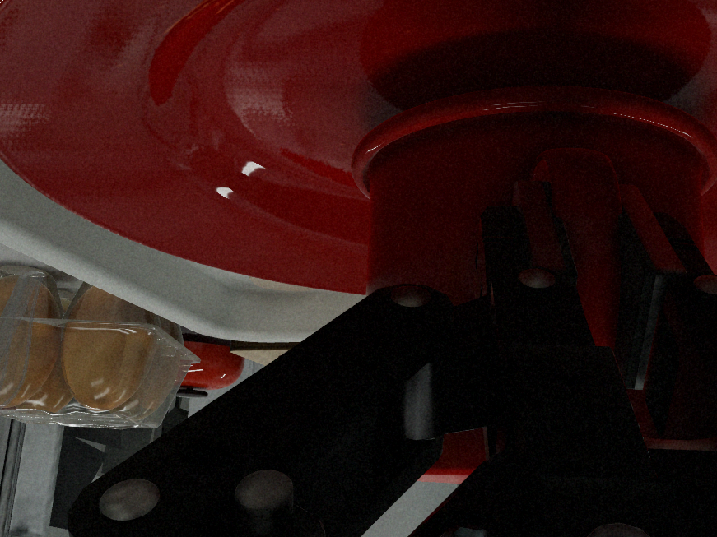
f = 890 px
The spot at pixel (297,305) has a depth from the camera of 17.1in.
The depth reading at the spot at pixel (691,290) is 4.9in.
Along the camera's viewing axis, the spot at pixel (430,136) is 7.7in out.
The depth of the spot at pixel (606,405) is 3.7in.
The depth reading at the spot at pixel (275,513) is 3.5in.
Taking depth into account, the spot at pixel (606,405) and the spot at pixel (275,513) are 1.4in apart.
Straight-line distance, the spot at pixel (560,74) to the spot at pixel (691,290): 3.7in.
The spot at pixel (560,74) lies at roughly 8.1in from the camera.
